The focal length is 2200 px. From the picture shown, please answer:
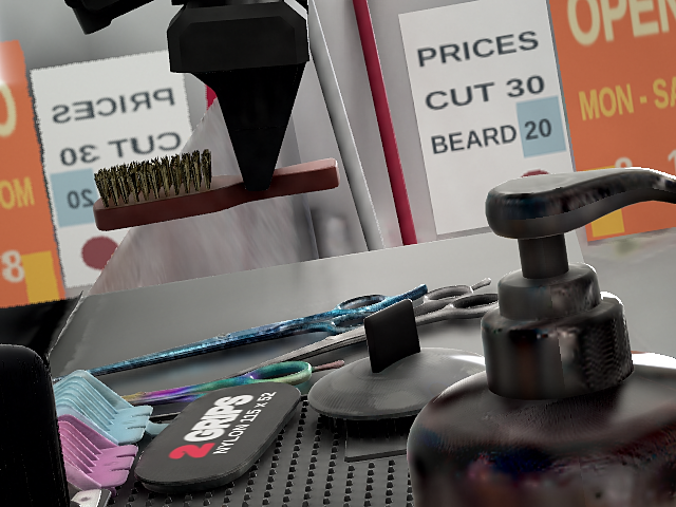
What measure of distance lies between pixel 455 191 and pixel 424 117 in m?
0.101

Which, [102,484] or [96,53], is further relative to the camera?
[96,53]

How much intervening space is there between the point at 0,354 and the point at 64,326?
1.791 ft

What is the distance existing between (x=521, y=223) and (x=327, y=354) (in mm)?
580

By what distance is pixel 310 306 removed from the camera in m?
1.125

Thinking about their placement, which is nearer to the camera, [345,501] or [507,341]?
[507,341]

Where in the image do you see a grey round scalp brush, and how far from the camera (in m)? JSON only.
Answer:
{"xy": [412, 370], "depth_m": 0.902}

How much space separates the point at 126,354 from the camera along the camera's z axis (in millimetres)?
1098

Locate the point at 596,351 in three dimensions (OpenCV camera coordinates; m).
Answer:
(0.055, 0.021, 0.467)

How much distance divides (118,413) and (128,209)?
13.3cm

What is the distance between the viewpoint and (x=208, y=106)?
73.83 inches

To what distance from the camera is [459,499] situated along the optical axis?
1.518 ft

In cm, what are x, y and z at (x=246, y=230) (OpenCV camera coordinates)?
(-8.6, -2.1, 206.4)

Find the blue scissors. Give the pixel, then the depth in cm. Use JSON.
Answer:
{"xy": [264, 333], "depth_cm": 107.3}

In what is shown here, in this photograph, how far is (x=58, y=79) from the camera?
125.7cm

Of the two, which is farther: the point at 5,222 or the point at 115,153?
the point at 115,153

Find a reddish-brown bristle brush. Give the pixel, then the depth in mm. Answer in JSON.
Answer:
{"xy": [146, 198], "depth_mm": 1058}

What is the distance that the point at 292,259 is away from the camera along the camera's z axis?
243.0cm

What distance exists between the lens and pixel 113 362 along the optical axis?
108.7 cm

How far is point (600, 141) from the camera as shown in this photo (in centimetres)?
270.4
